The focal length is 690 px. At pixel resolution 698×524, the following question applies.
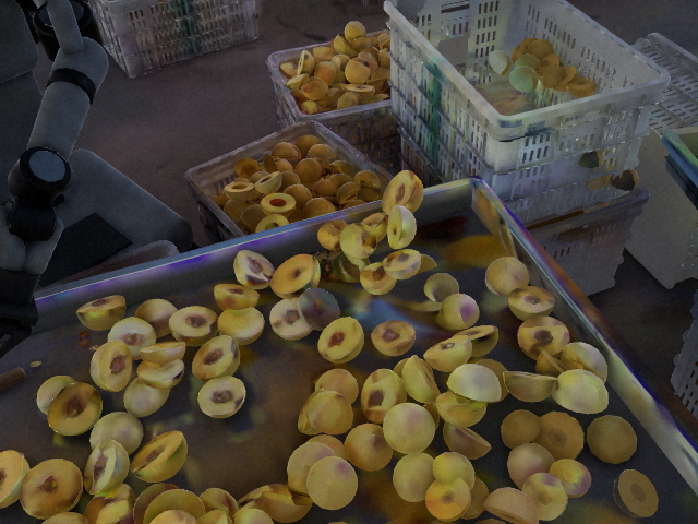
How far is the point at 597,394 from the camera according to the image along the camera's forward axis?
823 millimetres

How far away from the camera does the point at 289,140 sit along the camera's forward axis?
5.373ft

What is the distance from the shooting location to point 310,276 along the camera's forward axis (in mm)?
1039

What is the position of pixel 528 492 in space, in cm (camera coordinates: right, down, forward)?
(20.4, 26.2, 77.7)

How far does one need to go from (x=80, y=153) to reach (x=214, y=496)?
119.4 cm

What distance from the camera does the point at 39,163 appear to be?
2.928 feet

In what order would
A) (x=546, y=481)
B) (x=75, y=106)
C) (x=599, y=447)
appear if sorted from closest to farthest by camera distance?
(x=546, y=481)
(x=599, y=447)
(x=75, y=106)

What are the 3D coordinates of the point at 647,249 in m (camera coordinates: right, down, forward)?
(0.694, -0.029, 1.586)

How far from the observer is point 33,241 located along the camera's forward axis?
90.6 centimetres

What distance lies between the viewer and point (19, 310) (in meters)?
0.895

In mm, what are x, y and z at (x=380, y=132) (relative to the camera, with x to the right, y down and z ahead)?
(81, -335, 1775)

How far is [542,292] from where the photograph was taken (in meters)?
1.016

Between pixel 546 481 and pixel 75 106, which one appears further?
pixel 75 106

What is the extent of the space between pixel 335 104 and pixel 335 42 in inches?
8.16

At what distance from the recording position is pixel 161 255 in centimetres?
136.9

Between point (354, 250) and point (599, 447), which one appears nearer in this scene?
point (599, 447)

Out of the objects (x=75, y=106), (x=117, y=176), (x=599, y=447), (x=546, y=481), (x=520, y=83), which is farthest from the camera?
(x=117, y=176)

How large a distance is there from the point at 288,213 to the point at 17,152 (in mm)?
528

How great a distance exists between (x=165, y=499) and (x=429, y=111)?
0.962 meters

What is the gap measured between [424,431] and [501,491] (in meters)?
0.108

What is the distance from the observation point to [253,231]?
143.3 cm

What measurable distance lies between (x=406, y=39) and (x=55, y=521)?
1.092 metres

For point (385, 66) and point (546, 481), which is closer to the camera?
point (546, 481)
